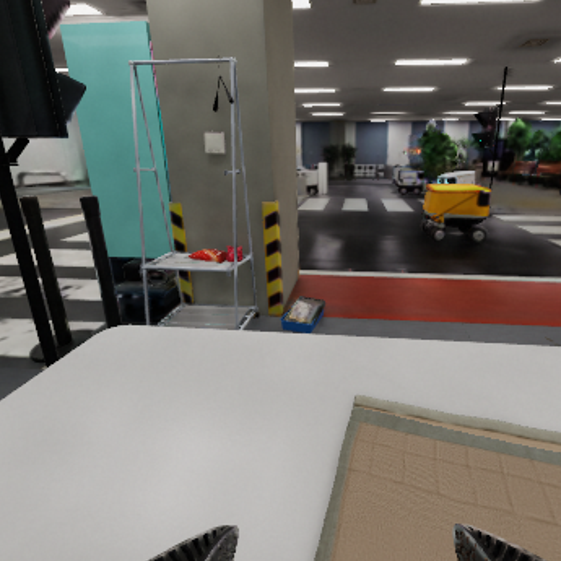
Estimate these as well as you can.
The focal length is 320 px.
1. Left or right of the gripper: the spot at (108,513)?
left
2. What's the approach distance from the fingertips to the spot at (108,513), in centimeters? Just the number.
15.0
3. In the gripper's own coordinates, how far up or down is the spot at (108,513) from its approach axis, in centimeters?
down 10.2
